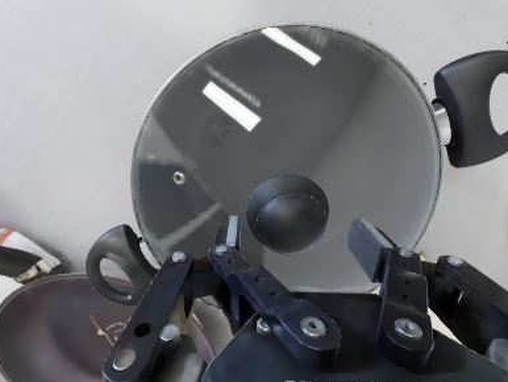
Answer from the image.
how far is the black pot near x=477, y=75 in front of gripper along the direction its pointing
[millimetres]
45 millimetres
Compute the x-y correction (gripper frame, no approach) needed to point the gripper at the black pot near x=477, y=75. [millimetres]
Right: 126 millimetres, then up: 91 millimetres
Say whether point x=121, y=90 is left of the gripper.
Yes
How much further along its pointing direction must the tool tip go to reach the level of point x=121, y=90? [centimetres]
15.8 centimetres
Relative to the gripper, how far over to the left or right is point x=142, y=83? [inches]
Left: 5.6 inches
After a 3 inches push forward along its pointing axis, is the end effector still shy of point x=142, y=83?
Yes
